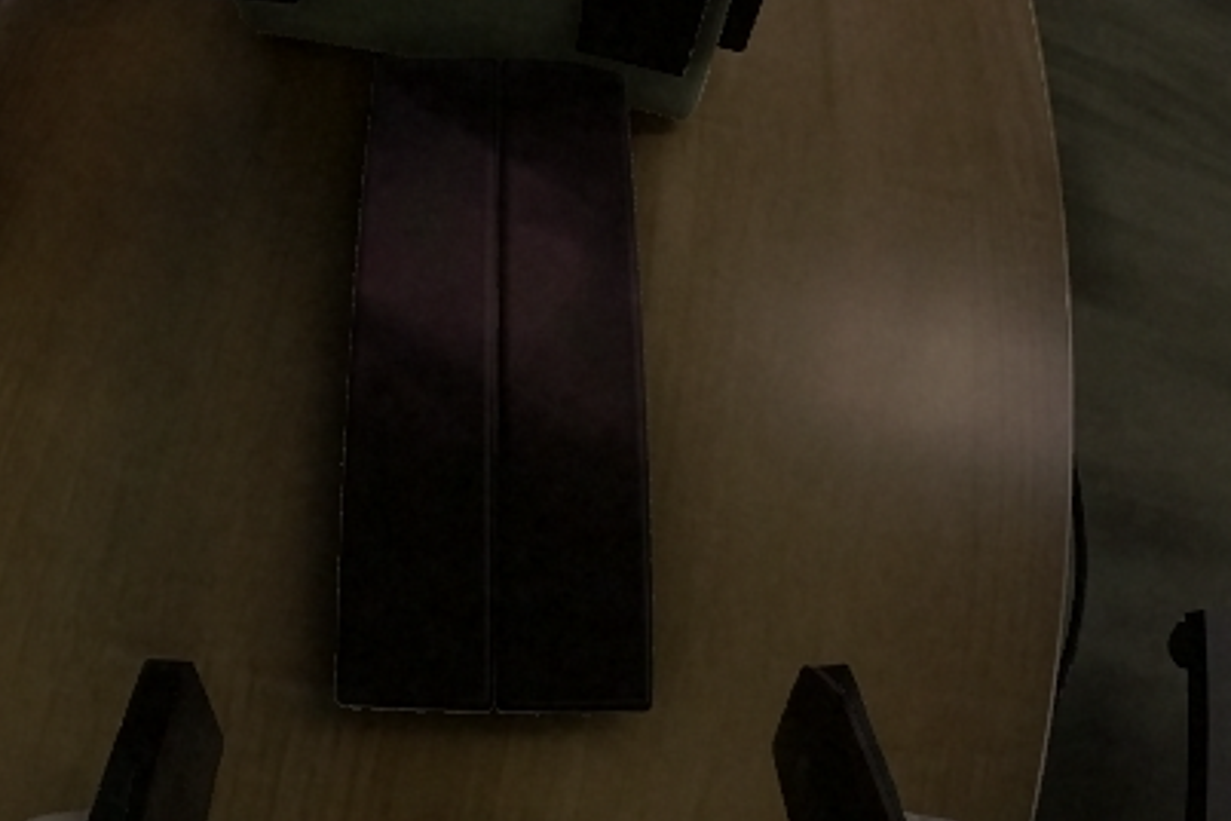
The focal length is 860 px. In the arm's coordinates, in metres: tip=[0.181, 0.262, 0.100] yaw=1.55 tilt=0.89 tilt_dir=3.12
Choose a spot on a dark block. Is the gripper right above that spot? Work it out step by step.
Dark block: at (540, 249)
Spot straight below the gripper: (498, 646)
Gap right in the image: about 0.009 m
Gap up in the image: about 0.086 m
Image right, in the arm's axes = (cos(yaw), sin(yaw)) = (cos(1.55), sin(1.55)) = (0.021, 1.000)
Image up, in the arm's axes = (-sin(yaw), cos(yaw)) = (-1.000, 0.021)
Move = gap right * image right + gap up * image up = 0.009 * (0.021, 1.000) + 0.086 * (-1.000, 0.021) = (-0.086, 0.011) m
Target = tip + move = (0.181, 0.262) + (-0.086, 0.011) = (0.095, 0.273) m
Distance to move = sqrt((-0.086)^2 + 0.011^2) = 0.087 m
Lined up (within 0.02 m)? 0.087 >= 0.02, so no
